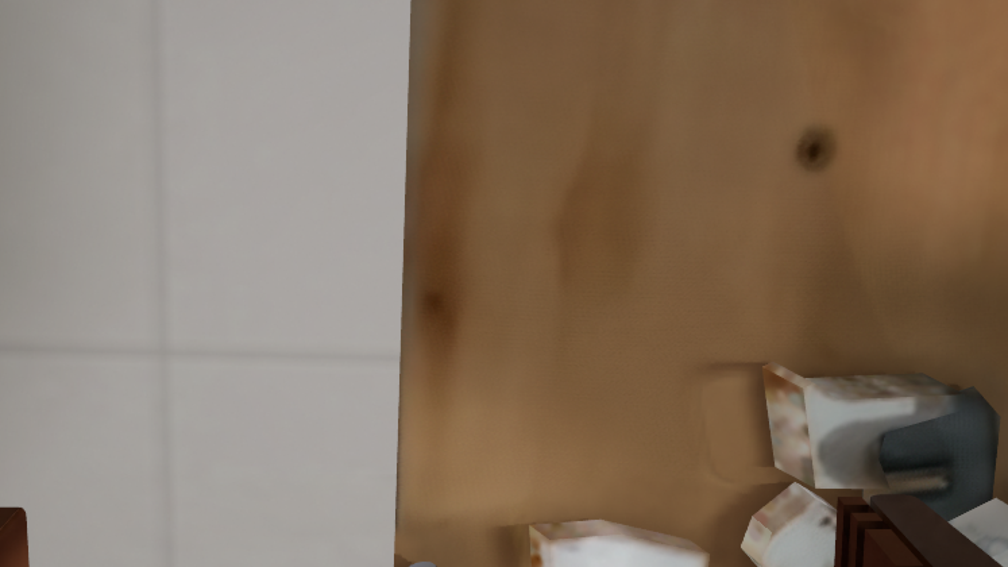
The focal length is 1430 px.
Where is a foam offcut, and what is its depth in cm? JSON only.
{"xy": [811, 429], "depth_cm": 32.1}
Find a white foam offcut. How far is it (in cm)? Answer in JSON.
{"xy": [595, 563], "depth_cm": 33.4}
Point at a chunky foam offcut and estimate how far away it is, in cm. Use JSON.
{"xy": [783, 536], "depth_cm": 33.3}
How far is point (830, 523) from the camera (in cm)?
33.2
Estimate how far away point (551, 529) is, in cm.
33.5
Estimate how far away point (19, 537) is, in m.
0.118
